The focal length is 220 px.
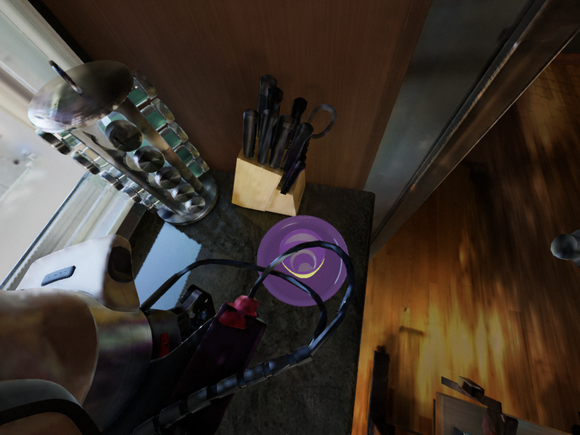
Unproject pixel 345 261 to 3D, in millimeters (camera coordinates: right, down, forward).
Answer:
(39, 31, 154)

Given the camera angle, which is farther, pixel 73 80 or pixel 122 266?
pixel 73 80

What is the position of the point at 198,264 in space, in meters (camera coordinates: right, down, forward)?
(-0.081, 0.042, 0.193)

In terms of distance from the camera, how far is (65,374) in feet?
0.332

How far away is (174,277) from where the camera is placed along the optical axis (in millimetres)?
189

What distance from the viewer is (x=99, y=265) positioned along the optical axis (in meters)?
0.154

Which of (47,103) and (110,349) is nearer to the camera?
(110,349)

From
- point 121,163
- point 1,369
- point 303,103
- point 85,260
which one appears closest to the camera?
point 1,369

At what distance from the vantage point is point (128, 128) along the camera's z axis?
0.336 metres

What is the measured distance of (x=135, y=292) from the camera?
17.0cm

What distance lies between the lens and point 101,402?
11.8 centimetres

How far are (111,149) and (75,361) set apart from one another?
38.7 centimetres

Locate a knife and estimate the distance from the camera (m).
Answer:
[250,145], 0.368 m

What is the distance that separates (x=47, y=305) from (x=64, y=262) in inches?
2.63

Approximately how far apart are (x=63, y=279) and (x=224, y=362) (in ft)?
0.408

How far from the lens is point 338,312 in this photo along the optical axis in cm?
14.3

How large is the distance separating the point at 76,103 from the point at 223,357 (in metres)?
0.416

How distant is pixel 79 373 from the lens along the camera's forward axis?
10.7 cm
